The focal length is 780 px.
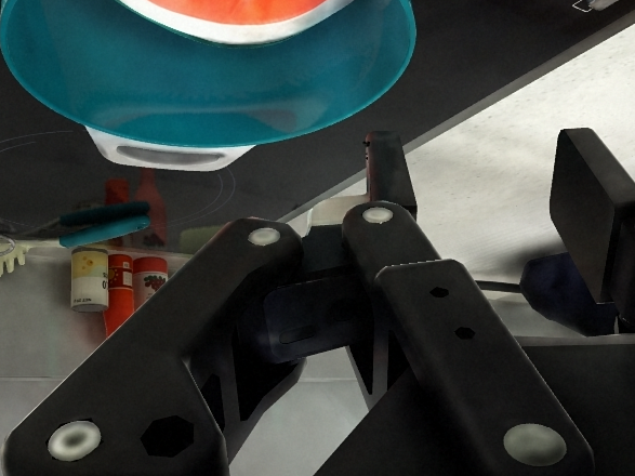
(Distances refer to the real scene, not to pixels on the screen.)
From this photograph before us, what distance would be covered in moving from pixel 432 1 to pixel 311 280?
0.253m

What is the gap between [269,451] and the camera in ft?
2.433

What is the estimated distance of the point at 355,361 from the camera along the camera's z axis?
0.423ft

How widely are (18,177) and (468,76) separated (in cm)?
27.9

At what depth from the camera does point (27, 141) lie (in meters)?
0.438

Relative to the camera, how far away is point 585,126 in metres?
0.494

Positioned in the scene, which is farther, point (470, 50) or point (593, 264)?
point (470, 50)

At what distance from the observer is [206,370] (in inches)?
4.02

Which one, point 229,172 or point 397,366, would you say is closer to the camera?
point 397,366

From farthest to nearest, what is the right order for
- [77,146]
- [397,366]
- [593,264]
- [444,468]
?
[77,146]
[593,264]
[397,366]
[444,468]

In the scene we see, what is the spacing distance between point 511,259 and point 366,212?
0.688 metres

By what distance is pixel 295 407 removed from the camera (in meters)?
0.774

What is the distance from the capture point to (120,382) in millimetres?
91

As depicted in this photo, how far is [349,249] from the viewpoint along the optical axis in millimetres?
123

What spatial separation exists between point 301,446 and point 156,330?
0.691 meters

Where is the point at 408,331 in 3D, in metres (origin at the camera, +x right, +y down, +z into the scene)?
(0.011, 0.011, 0.094)

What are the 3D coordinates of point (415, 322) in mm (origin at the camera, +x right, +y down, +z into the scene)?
(12, 10, 94)
